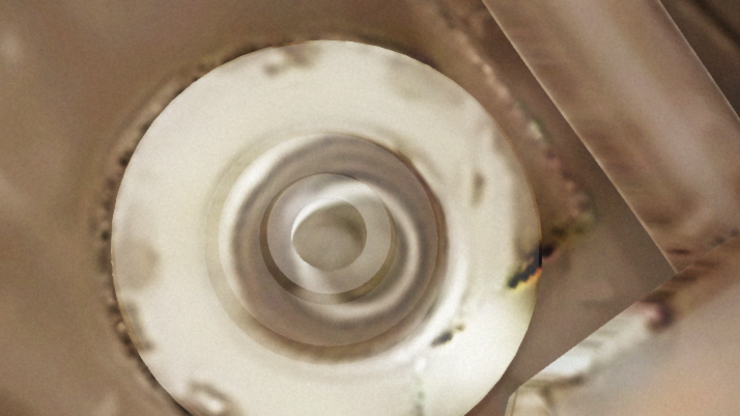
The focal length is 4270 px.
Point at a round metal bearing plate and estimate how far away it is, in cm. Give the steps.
Position in the image: (356, 230)
Edge pixels: (111, 251), (542, 251)
Span in pixels = 542 - 111 = 431 px
Physical span ≈ 6.3 cm
Depth = focal length × physical span / span in pixels = 4270 × 6.3 / 431 = 62.4 cm
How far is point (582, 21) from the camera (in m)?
0.617
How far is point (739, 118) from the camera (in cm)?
61.8
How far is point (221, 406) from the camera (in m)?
0.619
